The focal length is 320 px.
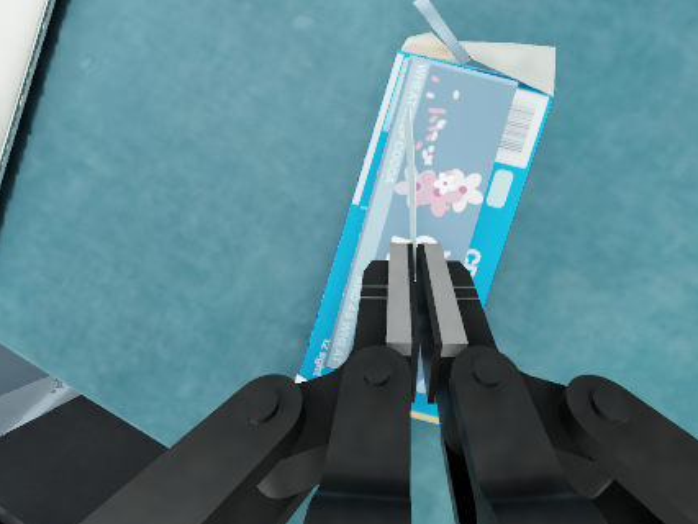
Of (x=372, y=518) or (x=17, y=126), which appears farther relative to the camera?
(x=17, y=126)

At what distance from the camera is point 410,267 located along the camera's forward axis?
0.080 meters

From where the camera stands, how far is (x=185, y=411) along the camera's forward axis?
28.4 centimetres

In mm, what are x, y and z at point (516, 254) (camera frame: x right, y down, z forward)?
(134, -8, 228)

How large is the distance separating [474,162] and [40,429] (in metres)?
0.480

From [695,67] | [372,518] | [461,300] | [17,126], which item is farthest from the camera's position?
[17,126]

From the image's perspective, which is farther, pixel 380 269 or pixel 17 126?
pixel 17 126

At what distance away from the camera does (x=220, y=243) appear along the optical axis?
265 millimetres

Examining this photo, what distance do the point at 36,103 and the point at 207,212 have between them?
0.161 m

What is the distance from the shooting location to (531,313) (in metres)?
0.231

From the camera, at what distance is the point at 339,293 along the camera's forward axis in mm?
192

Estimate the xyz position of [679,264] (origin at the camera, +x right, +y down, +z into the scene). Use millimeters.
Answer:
(257, 0, 208)

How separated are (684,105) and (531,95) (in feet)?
0.509

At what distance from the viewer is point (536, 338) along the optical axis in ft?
0.762

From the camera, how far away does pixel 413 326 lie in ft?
0.214

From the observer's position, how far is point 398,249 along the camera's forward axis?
8.6 cm

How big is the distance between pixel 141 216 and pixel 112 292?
6.4 cm

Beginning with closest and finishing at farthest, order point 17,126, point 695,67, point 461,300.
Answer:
point 461,300, point 695,67, point 17,126

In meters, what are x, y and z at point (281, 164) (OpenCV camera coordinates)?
(-0.048, -0.080, 0.250)

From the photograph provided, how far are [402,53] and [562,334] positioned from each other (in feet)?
0.761

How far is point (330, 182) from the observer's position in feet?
0.805

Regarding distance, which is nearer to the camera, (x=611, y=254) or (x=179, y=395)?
(x=611, y=254)

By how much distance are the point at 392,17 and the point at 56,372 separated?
1.268ft
